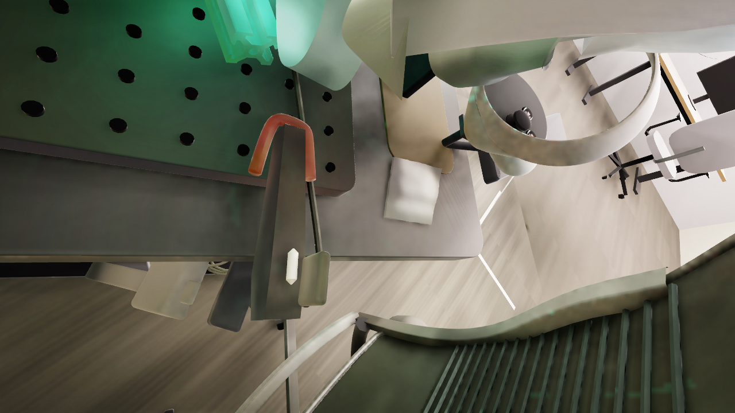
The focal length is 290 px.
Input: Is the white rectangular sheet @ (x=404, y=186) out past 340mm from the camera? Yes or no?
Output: No
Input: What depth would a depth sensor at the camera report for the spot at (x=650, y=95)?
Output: Roughly 157mm from the viewpoint.
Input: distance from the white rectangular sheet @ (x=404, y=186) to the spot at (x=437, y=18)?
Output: Roughly 152mm.
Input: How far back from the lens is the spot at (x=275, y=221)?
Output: The spot at (x=275, y=221) sits about 133mm away.
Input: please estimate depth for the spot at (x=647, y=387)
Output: 182mm.
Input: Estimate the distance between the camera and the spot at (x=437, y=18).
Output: It's roughly 86mm from the lens.
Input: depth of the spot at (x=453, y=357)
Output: The spot at (x=453, y=357) sits about 426mm away.
